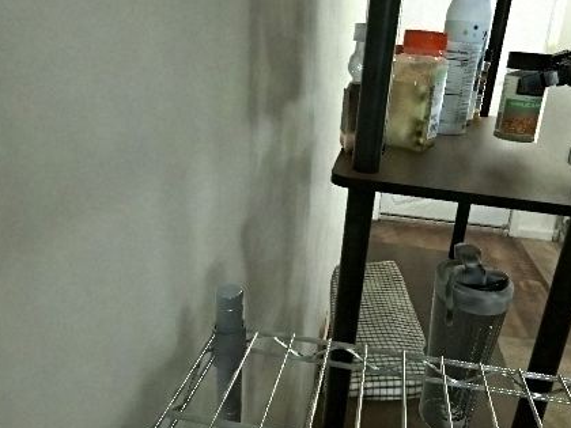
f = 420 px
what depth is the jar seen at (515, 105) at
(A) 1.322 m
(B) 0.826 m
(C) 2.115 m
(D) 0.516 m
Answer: D
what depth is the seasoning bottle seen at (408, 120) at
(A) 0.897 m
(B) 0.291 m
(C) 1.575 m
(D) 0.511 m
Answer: D
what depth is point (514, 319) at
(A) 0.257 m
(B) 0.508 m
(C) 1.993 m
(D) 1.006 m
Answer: C
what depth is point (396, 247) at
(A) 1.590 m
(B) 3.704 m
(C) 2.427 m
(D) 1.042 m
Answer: D
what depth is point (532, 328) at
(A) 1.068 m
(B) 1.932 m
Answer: B
